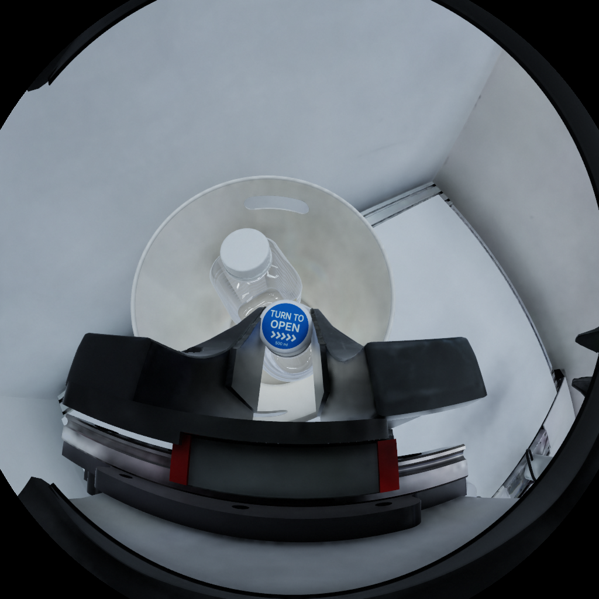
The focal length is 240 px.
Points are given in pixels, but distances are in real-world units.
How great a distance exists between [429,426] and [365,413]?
43.8cm

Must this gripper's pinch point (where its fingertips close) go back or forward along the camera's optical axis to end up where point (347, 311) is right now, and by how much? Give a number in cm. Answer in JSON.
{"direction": "forward", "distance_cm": 11.1}

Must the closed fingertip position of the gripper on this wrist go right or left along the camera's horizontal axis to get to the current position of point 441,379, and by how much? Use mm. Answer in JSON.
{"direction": "right", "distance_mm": 30}

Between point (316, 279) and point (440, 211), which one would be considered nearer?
point (316, 279)

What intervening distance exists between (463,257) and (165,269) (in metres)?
0.581

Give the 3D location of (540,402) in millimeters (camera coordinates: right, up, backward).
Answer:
(643, -274, -351)

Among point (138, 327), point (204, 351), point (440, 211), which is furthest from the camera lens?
point (440, 211)

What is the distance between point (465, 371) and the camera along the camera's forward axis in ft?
0.105

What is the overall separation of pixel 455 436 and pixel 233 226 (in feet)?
1.689

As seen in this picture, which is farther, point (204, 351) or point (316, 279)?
point (316, 279)

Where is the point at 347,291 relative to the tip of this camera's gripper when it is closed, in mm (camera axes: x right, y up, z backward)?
(58, 13, -105)

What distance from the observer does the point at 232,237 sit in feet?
0.580

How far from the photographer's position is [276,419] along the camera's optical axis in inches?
5.35

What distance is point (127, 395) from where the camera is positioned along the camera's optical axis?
2.9 cm

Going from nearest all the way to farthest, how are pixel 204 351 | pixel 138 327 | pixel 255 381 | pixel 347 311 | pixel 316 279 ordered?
1. pixel 204 351
2. pixel 255 381
3. pixel 138 327
4. pixel 347 311
5. pixel 316 279

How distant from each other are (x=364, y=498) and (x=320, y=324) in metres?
0.089

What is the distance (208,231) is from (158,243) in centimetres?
5.8

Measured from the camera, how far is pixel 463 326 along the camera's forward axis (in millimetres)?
408

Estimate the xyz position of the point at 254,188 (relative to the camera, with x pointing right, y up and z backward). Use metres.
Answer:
(-0.040, 0.099, -0.193)

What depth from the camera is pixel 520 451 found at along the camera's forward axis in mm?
312

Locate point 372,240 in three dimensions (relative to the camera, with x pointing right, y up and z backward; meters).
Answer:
(0.057, 0.045, -0.173)

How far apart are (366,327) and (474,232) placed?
57.1 cm

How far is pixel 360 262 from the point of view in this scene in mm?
204

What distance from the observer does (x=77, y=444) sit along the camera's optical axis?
26 millimetres

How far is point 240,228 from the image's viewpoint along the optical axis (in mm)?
238

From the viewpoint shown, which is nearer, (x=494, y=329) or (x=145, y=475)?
(x=145, y=475)

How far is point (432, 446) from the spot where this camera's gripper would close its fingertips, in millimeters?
414
